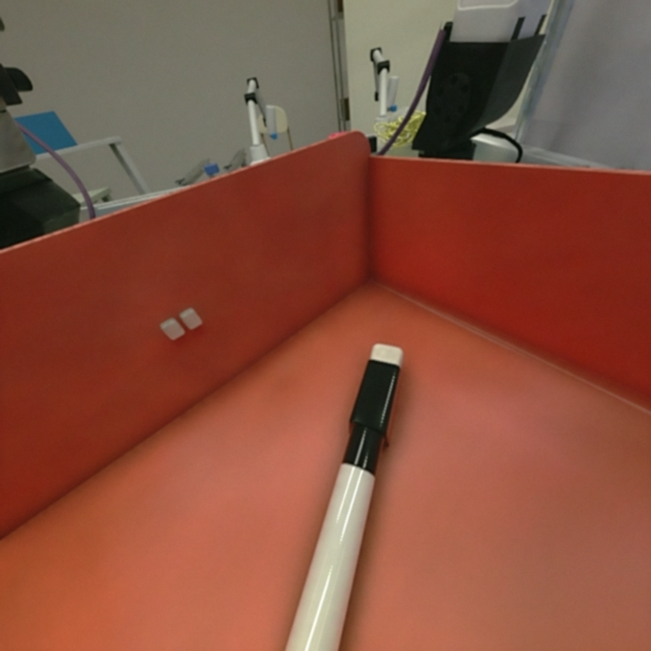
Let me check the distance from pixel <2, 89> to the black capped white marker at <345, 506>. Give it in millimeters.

~143 mm

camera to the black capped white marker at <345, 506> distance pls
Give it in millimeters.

~57 mm

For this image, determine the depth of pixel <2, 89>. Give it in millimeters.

~67 mm

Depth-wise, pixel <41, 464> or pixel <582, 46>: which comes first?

Pixel <41, 464>

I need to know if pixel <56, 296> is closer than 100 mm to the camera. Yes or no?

Yes

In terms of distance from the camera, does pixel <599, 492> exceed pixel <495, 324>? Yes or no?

No

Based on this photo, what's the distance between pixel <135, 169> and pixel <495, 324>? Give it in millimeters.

~1826 mm

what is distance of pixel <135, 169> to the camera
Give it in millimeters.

~1299 mm

